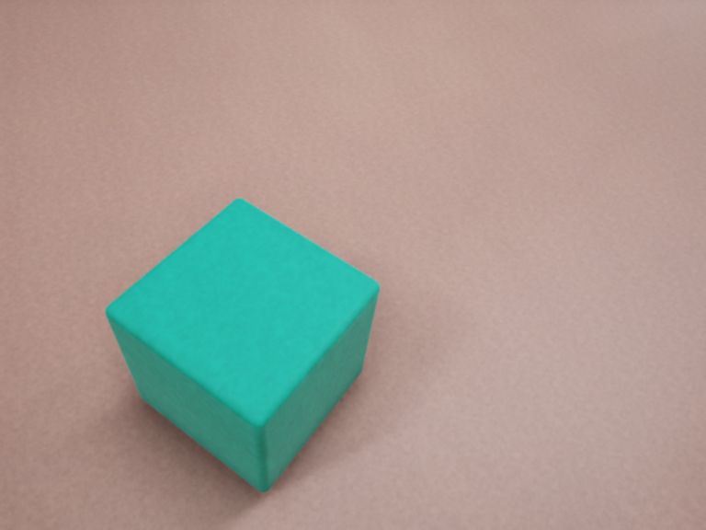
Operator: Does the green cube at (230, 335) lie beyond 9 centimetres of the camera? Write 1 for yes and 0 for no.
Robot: 1
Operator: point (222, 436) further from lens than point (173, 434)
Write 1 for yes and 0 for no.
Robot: 0
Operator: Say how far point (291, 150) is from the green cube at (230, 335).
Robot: 13.2 centimetres
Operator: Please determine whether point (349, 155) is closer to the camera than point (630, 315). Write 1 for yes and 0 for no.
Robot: 0
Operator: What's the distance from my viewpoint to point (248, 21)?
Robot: 31.6 centimetres
